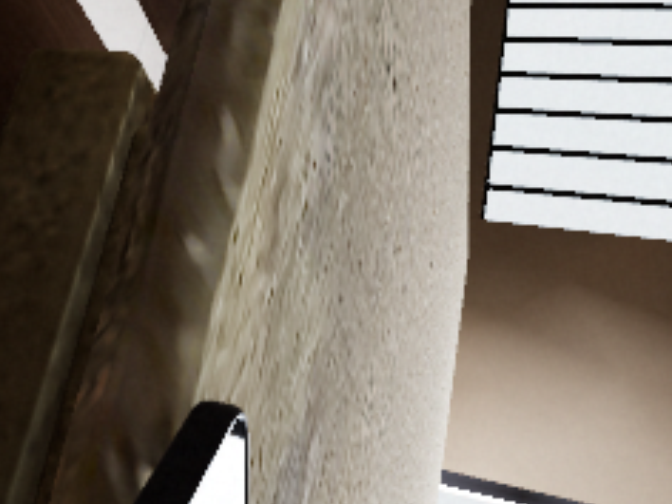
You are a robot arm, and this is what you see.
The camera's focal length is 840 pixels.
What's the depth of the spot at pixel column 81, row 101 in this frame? around 0.827 meters
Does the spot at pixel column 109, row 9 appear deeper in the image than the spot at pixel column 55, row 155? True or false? true
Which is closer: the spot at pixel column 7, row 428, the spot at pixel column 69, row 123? the spot at pixel column 7, row 428
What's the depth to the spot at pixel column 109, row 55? around 0.845 meters
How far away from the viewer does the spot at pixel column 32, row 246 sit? around 0.770 meters
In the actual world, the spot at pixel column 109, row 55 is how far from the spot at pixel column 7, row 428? around 0.392 meters
